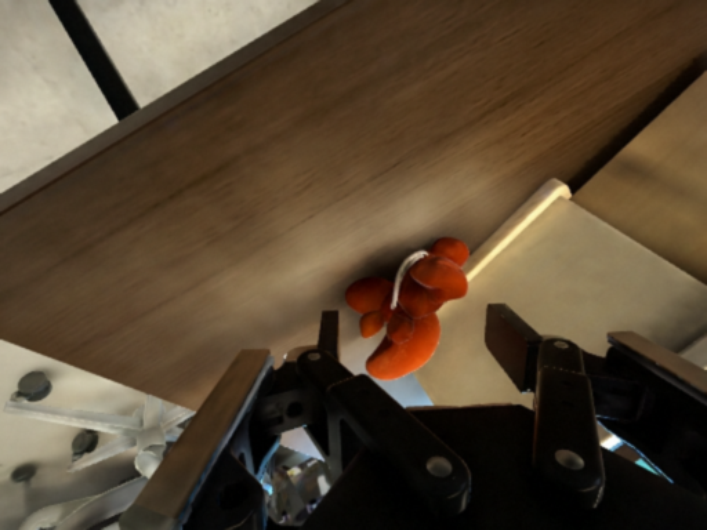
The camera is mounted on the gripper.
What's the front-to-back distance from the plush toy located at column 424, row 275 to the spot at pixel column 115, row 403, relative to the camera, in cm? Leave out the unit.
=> 102.6
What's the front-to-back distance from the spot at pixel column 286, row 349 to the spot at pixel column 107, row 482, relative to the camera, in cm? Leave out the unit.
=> 123.3
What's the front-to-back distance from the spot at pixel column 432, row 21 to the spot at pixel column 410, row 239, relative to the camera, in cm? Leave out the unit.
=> 6.8
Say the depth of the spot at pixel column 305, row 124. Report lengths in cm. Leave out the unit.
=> 12.3
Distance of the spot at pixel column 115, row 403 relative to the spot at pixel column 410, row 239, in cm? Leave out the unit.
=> 136.5
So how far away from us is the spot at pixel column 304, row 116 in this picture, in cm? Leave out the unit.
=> 12.1
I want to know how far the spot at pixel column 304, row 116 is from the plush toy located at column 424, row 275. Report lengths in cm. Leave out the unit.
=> 7.8
